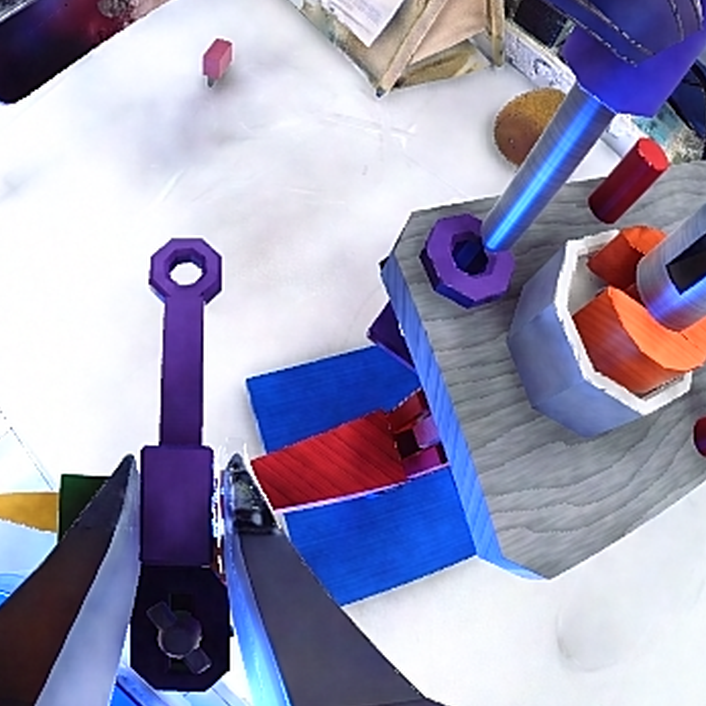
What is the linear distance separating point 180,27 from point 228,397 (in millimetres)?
302

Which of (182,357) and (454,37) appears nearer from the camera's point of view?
(182,357)

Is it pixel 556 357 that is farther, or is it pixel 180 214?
pixel 180 214

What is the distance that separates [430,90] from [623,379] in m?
0.367

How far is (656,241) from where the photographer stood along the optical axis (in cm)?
8.6

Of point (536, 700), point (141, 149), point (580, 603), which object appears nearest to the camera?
point (536, 700)

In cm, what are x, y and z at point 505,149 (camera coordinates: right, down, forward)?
(11.3, -13.9, 36.0)

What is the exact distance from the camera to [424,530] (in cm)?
26.9

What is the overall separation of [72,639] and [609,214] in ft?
0.435

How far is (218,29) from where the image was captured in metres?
0.369

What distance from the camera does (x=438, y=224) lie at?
0.104 m

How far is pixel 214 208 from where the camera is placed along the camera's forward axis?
314 millimetres

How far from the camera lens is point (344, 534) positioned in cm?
26.0

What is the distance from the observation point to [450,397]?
0.097 meters

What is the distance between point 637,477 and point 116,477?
0.101 m

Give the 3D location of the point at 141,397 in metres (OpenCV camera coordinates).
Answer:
(-0.109, 0.025, 0.268)

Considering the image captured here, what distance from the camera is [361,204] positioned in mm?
337
